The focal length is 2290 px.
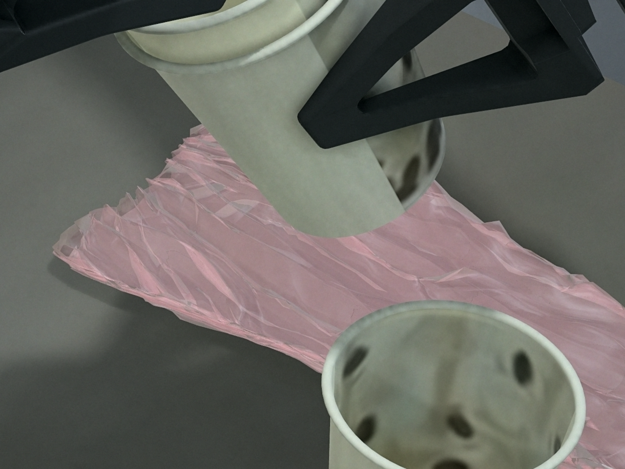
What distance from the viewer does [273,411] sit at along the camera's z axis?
78.5 cm

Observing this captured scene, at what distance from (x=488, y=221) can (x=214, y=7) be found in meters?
0.328

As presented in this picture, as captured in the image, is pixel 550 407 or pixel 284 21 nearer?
pixel 284 21

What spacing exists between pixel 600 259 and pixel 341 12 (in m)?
0.288

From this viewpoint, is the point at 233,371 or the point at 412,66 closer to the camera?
the point at 412,66

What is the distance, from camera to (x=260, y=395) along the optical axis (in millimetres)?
790

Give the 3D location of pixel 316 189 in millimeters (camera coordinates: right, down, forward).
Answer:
(1, -13, 648)

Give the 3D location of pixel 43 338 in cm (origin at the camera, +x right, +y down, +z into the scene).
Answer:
(-9.4, 3.6, 80.0)

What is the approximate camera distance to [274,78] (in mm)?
606

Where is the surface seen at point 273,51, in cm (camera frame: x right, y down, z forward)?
(-1.0, -4.7, 59.4)

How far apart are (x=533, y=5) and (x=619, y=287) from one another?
26.7 cm

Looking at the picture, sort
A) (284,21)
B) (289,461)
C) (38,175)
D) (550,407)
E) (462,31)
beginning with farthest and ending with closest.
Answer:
(462,31), (38,175), (289,461), (550,407), (284,21)

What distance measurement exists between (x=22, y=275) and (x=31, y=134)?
81 millimetres

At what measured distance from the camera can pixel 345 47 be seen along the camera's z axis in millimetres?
611

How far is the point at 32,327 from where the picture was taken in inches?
31.64

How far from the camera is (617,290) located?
0.852 metres

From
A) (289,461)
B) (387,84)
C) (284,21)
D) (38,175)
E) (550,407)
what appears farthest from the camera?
(38,175)

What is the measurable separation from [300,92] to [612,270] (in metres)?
0.278

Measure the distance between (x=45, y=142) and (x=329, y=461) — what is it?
244 mm

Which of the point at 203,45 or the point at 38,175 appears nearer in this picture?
the point at 203,45

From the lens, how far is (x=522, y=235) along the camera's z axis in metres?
0.870

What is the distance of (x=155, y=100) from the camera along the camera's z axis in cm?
90.8

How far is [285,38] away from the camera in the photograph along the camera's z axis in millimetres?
594
